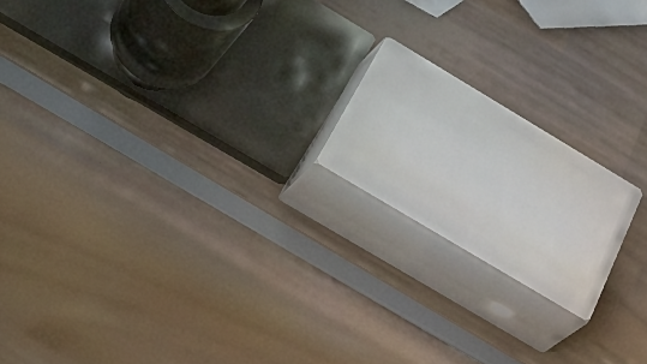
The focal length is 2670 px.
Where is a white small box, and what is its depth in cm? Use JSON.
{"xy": [491, 242], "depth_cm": 117.1}
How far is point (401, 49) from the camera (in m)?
1.183
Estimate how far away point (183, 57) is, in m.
1.120
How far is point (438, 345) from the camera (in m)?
1.152
